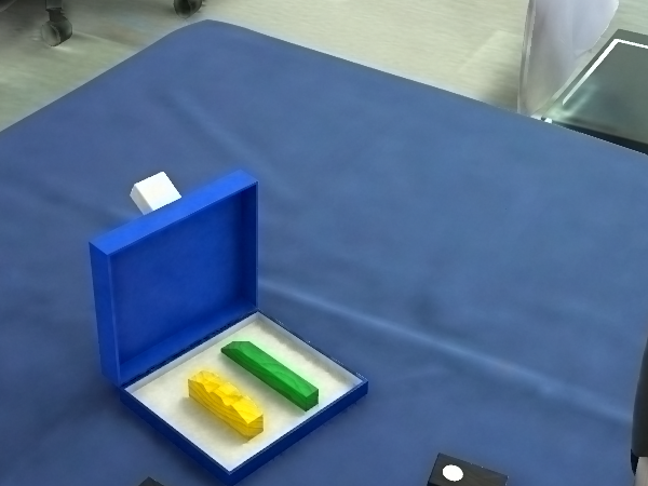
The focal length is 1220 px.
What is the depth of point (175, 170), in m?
0.955
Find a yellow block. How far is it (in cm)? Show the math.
Position in the image: (242, 414)
Endpoints: (192, 376), (263, 430)
Apparent span = sqrt((263 - 192)**2 + (430 - 376)**2) = 89 px
Physical span ~ 5.5 cm
Distance from the camera = focal length * physical span / apparent span = 1220 * 5.5 / 89 = 75.4 cm
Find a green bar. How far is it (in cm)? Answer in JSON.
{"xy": [254, 361], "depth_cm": 75.0}
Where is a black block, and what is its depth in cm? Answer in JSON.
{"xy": [471, 485], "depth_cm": 65.3}
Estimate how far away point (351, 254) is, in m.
0.872
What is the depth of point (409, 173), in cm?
96.7
